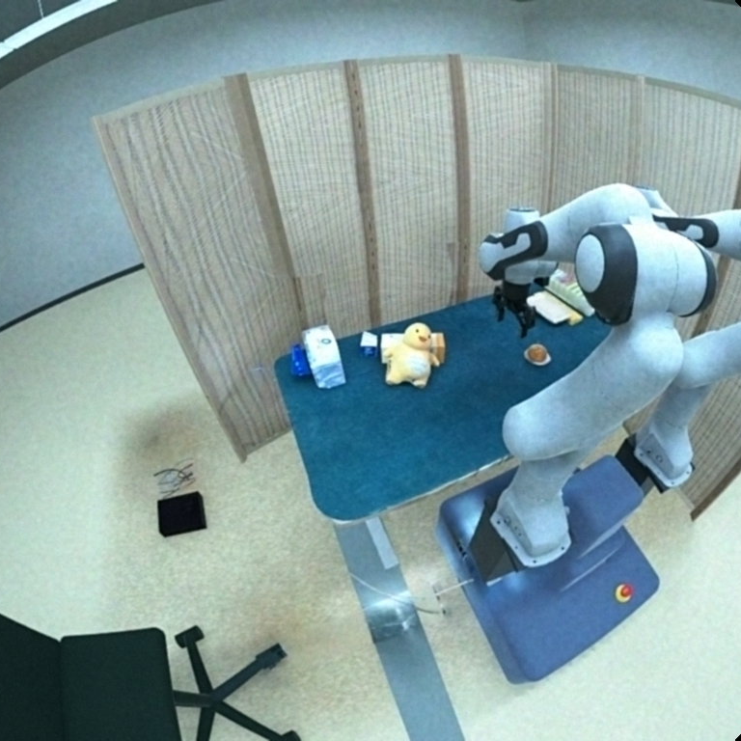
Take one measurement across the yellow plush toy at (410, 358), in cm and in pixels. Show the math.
Actual size: about 17.7 cm
Edge pixels: (407, 328), (413, 383)
Apparent size = sqrt((413 - 407)^2 + (383 - 328)^2) = 55 px
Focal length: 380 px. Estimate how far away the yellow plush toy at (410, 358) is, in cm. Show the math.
Depth = focal length * actual size / apparent size = 380 * 17.7 / 55 = 122.3 cm
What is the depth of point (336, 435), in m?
1.103
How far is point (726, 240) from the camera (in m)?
0.422
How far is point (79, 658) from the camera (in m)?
0.825
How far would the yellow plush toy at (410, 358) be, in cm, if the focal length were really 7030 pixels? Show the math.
Depth = focal length * actual size / apparent size = 7030 * 17.7 / 55 = 2262.4 cm
